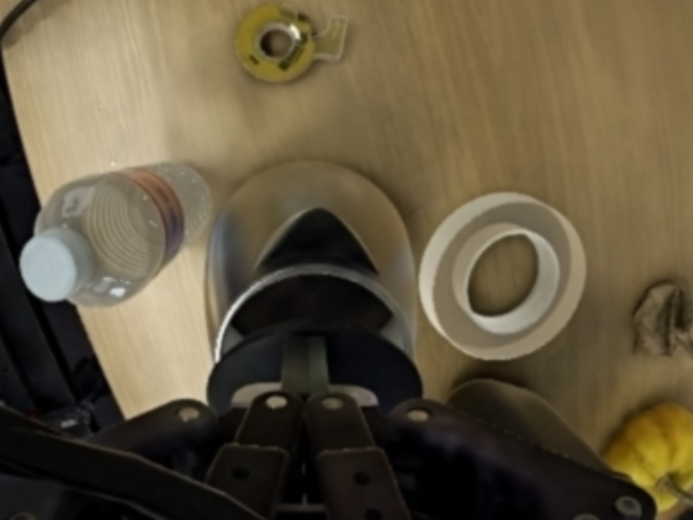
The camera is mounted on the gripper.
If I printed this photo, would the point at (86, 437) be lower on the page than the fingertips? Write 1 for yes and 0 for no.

1

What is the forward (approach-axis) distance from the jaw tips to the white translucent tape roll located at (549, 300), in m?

0.190

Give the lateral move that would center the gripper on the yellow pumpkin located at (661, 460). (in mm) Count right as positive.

+337

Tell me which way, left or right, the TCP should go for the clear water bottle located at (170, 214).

left

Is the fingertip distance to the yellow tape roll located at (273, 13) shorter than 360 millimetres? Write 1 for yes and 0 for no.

1

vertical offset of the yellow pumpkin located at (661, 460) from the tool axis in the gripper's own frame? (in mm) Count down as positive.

+200

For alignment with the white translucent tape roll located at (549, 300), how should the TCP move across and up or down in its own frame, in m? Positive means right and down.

[+0.187, +0.045]

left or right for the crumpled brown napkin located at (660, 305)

right

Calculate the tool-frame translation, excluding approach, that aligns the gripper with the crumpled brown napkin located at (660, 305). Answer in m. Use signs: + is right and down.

[+0.323, +0.060]

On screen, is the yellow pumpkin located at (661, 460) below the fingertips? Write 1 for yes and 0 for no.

1

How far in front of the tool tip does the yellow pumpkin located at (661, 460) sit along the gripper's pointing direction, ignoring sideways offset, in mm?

157

